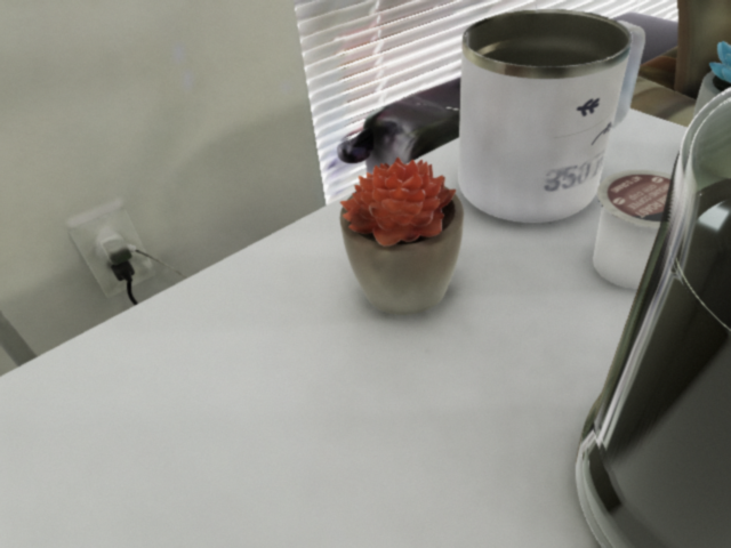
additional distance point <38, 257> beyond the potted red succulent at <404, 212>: 406 millimetres.
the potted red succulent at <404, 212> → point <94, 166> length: 526 millimetres.
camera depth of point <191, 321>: 300 millimetres.
